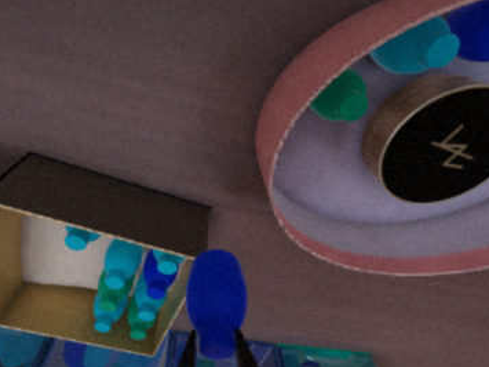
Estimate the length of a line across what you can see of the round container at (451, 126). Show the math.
Actual span ~ 7.7 cm
Edge pixels: (401, 87), (486, 181)
Span in the image = sqrt((486 - 401)**2 + (181 - 87)**2) = 127 px
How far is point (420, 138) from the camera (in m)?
0.153
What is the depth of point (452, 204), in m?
0.212
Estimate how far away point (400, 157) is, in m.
0.160
